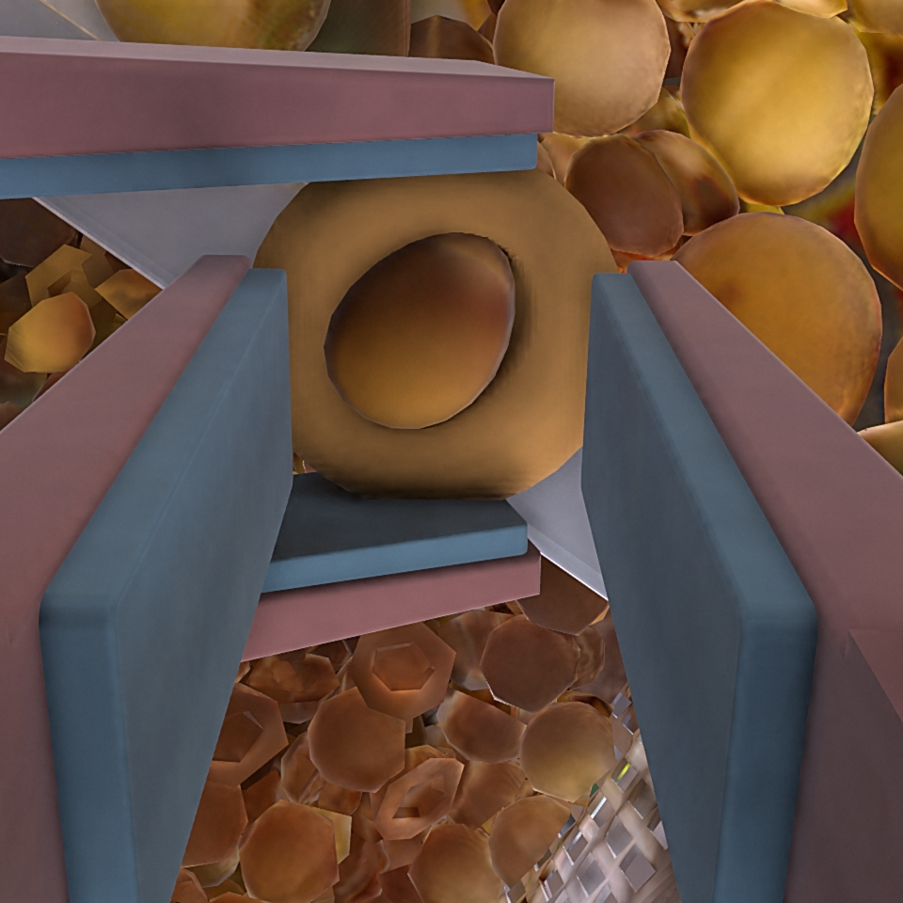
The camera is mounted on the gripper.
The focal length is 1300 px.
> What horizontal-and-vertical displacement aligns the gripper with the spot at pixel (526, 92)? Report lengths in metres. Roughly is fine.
right 0.01 meters; up 0.02 meters
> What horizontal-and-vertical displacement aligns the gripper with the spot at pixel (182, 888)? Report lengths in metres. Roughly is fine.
left 0.08 meters; down 0.25 meters
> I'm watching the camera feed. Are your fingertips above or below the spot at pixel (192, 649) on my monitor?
above
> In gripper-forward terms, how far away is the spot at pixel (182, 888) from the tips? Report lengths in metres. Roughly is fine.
0.23 meters
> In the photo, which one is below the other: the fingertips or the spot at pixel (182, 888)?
the spot at pixel (182, 888)
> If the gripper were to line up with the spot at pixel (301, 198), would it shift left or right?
left
